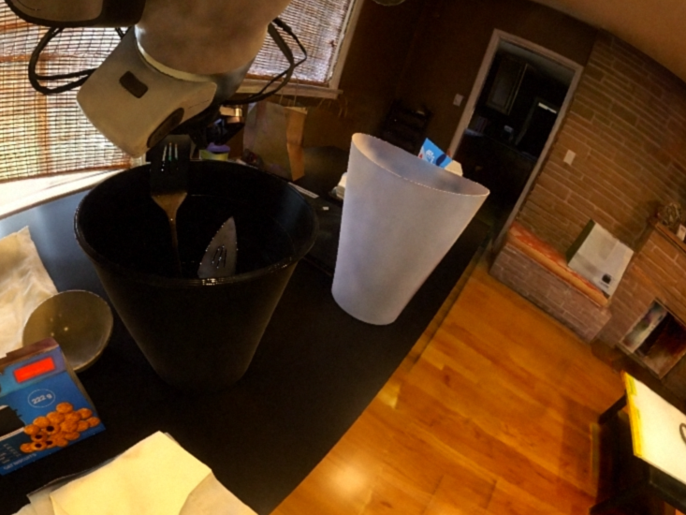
In this image, the depth of the brown paper bag located at x=278, y=156 is roughly 107.0 centimeters.
The z-distance from the camera to point x=385, y=502 is 93.4 centimeters.
Of point x=4, y=378 and the white bin located at x=376, y=276, the one sitting further away is the white bin located at x=376, y=276.
Of the blue box located at x=24, y=394 and point x=377, y=442, the one nearer the lens is the blue box located at x=24, y=394.
distance from the brown paper bag located at x=278, y=156 to the blue box located at x=24, y=394 is roughly 102.0 centimeters
Seen from the camera, point x=93, y=218 lies at a depth of 27.7 centimeters.
Judging by eye, point x=116, y=335 is 42.5 centimeters from the camera.
